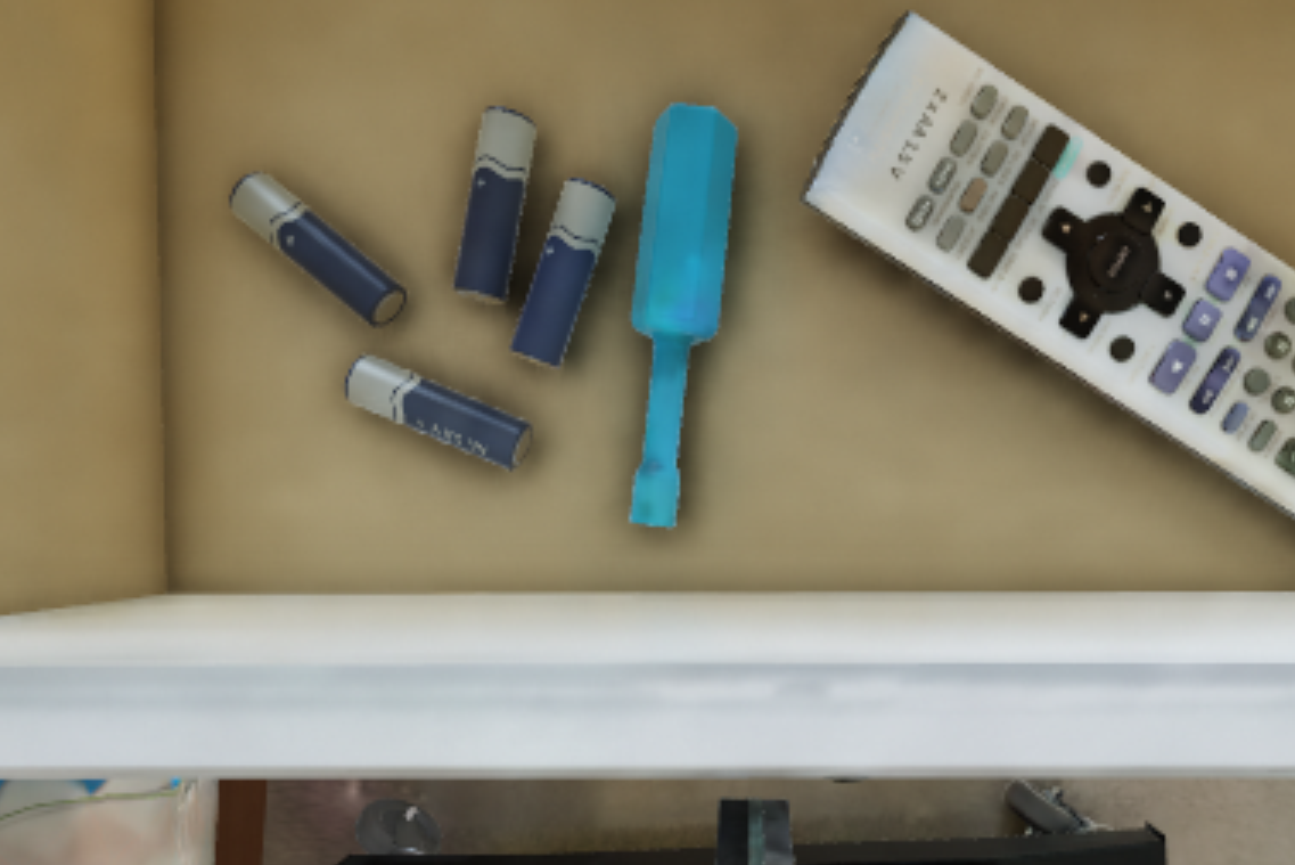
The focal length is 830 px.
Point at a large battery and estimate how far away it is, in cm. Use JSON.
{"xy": [551, 319], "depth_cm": 22.0}
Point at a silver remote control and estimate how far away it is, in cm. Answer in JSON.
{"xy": [985, 189], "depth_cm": 20.0}
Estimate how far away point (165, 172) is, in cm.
23.3
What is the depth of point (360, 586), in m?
0.23
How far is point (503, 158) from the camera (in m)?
0.22
